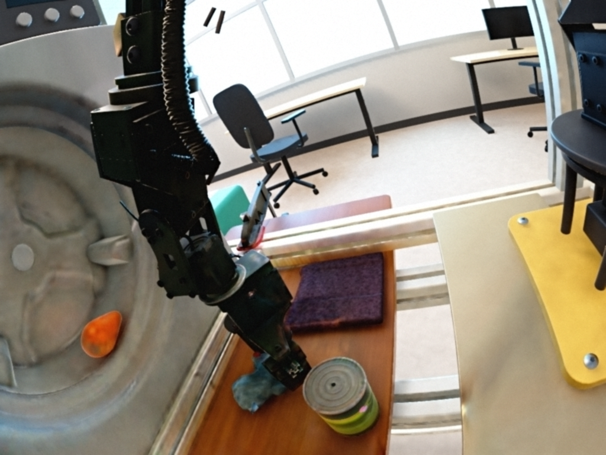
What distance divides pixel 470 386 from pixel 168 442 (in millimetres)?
239

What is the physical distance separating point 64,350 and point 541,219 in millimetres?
451

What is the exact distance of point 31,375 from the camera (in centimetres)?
14.7

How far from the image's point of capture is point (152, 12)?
3.47 inches

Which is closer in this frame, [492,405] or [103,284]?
[492,405]

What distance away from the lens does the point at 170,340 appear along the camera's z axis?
22.8 cm

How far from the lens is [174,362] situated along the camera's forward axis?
0.740 ft

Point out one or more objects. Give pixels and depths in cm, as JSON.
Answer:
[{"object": "purple cloth", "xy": [316, 300], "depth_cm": 30.8}, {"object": "can", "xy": [325, 394], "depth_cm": 16.1}]

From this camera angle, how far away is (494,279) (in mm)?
153

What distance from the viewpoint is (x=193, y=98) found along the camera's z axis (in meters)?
0.132

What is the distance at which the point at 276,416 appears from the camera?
21.2 centimetres

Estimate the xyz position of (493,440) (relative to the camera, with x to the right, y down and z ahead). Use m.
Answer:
(0.083, 0.093, 0.080)

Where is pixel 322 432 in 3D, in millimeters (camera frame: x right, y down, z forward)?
(16, 162, 186)

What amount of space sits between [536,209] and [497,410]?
0.170m

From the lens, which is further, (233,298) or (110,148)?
(233,298)

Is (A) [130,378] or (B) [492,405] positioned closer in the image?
(B) [492,405]

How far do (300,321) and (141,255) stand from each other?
0.578ft

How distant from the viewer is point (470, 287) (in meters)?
0.157
